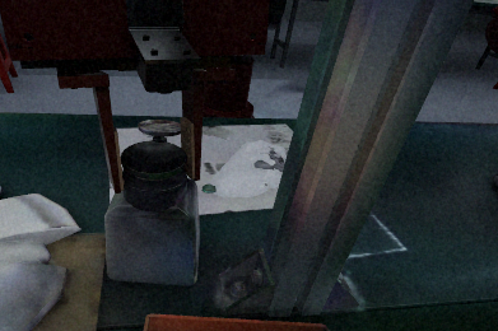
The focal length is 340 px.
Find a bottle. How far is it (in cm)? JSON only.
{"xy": [172, 260], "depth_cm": 24.3}
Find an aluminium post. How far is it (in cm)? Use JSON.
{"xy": [399, 63], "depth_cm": 15.1}
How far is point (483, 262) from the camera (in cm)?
31.4
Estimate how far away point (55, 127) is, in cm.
45.8
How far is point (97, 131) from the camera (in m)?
0.459
